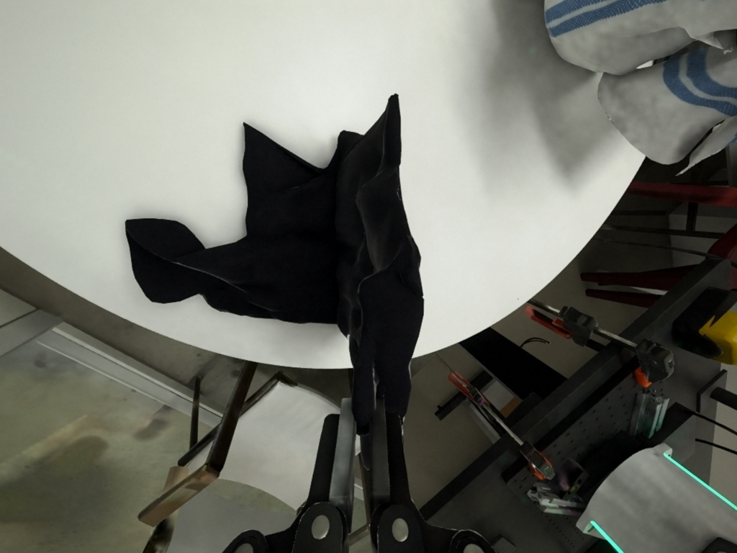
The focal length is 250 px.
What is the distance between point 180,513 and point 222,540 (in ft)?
0.47

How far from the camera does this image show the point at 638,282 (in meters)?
1.16

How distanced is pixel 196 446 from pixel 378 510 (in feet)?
2.79

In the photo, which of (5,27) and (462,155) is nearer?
(5,27)

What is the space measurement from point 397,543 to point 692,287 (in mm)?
543

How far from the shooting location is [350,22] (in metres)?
0.23

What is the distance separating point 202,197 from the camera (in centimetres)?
24.2

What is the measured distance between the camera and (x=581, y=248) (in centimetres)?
42.6

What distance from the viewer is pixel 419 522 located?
7.1cm

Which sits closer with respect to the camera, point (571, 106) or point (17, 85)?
point (17, 85)

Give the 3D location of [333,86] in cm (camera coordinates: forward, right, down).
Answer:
(24.5, -3.5, -18.9)

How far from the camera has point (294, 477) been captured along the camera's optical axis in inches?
32.18

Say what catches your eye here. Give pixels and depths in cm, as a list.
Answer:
- black shirt (358, 232): 20.8 cm

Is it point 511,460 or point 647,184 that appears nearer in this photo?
point 511,460

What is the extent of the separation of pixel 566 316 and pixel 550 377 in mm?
117

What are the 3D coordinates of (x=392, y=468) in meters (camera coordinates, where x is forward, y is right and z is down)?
(0.084, 0.008, 0.065)

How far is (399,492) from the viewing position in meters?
0.08

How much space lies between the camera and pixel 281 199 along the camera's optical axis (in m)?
0.23
